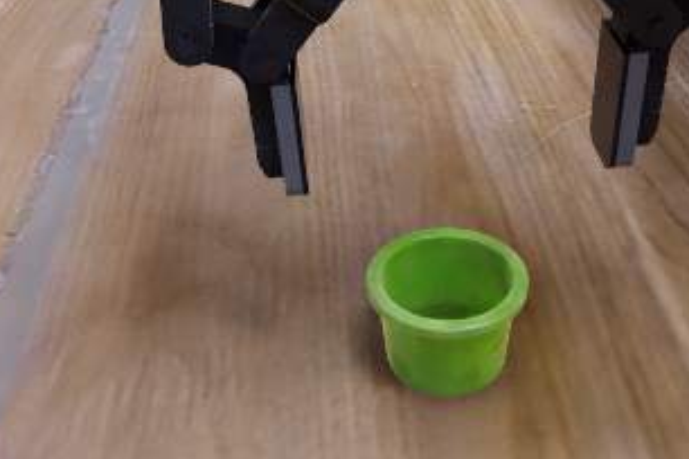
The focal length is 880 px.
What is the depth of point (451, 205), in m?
0.372
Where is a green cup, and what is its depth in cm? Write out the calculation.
Position in the image: (442, 352)
Opposite edges: (448, 227), (448, 396)
Apparent size = 396 - 227 = 169 px
True size ~ 5.7 cm
Depth = focal length * true size / apparent size = 880 * 5.7 / 169 = 29.7 cm
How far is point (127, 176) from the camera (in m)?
0.407
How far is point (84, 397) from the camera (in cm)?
29.8
